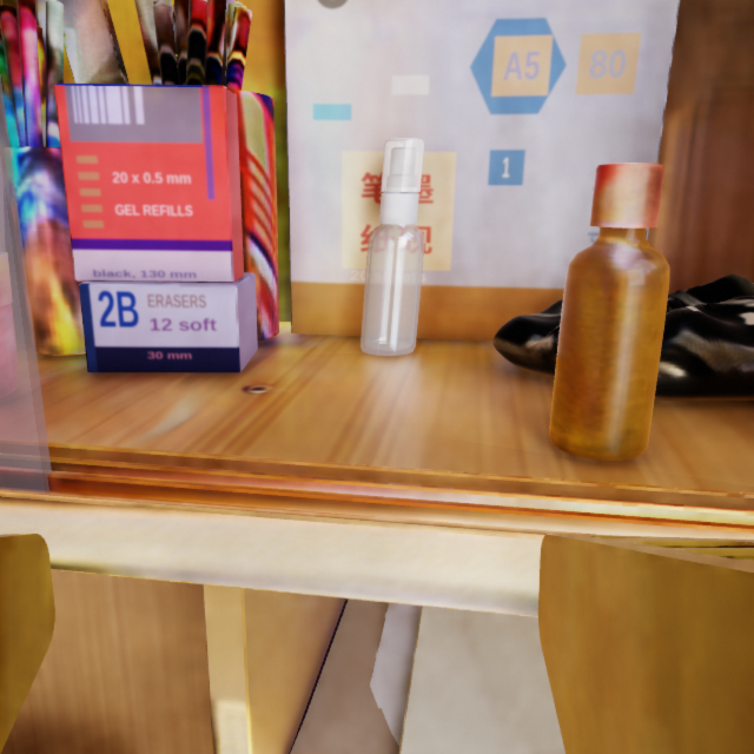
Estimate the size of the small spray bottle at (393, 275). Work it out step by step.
Physical span ≈ 8.1 cm
Edge pixels: (388, 355), (399, 192)
Apparent span = √((399 - 388)² + (355 - 192)²) = 163 px
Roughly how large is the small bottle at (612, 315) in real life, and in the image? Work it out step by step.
Physical span ≈ 7.2 cm
Edge pixels: (595, 459), (624, 227)
Apparent span = √((624 - 595)² + (459 - 227)²) = 234 px
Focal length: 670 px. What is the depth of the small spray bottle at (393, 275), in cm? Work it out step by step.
Depth = focal length × physical span / apparent span = 670 × 8.1 / 163 = 33.3 cm
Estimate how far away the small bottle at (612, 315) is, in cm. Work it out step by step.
Depth = focal length × physical span / apparent span = 670 × 7.2 / 234 = 20.6 cm
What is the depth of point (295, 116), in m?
0.366
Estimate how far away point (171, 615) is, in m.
0.520
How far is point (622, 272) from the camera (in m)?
0.200
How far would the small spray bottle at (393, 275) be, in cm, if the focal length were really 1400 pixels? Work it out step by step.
Depth = focal length × physical span / apparent span = 1400 × 8.1 / 163 = 69.6 cm
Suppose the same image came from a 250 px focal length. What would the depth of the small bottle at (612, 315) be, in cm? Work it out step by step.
Depth = focal length × physical span / apparent span = 250 × 7.2 / 234 = 7.7 cm
